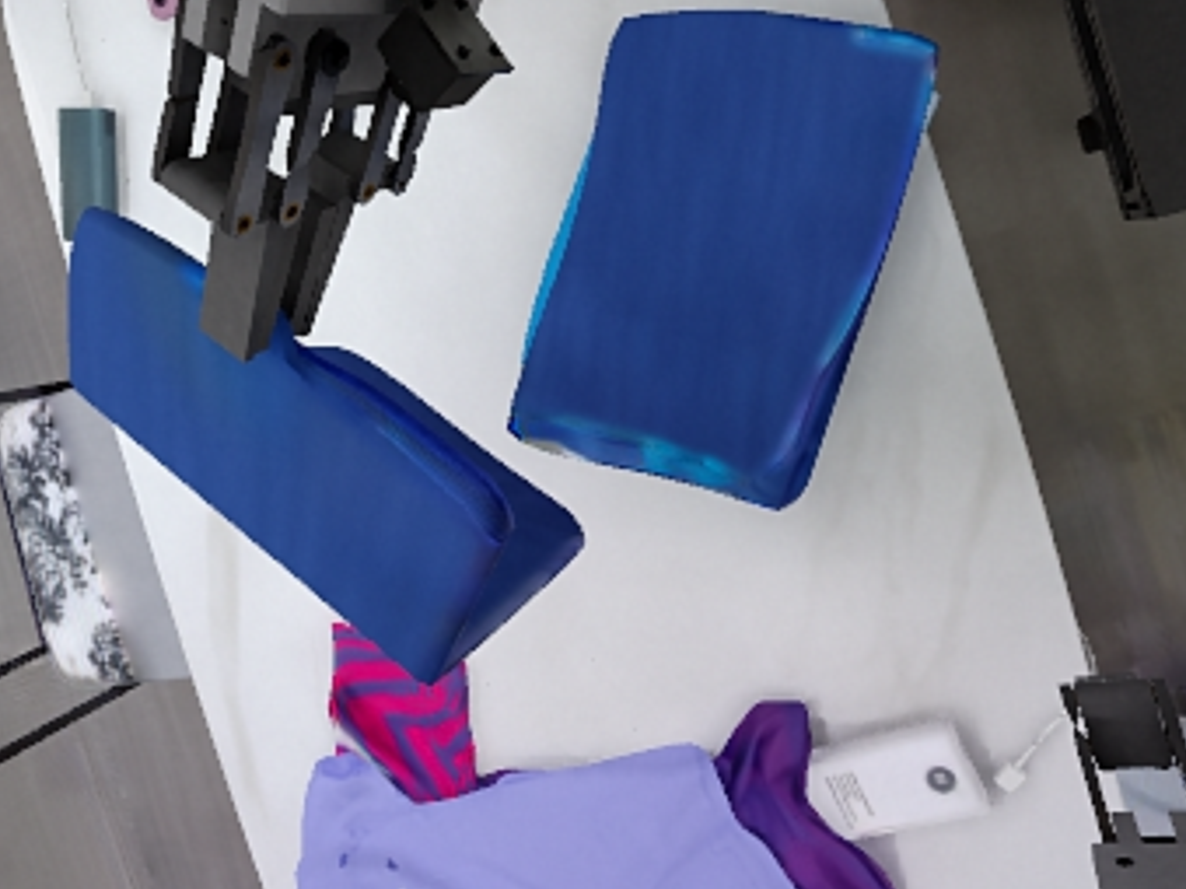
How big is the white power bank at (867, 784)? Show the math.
Physical span: about 12.7 cm
Edges: (808, 797), (972, 764)
Span in pixels = sqrt((972 - 808)^2 + (797 - 764)^2) = 167 px
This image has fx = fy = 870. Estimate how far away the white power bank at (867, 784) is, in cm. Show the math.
Depth = focal length * physical span / span in pixels = 870 * 12.7 / 167 = 66.2 cm
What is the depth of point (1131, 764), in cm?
31.5
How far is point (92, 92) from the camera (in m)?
0.941
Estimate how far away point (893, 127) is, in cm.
60.6
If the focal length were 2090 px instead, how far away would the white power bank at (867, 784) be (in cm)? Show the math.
Depth = focal length * physical span / span in pixels = 2090 * 12.7 / 167 = 158.9 cm
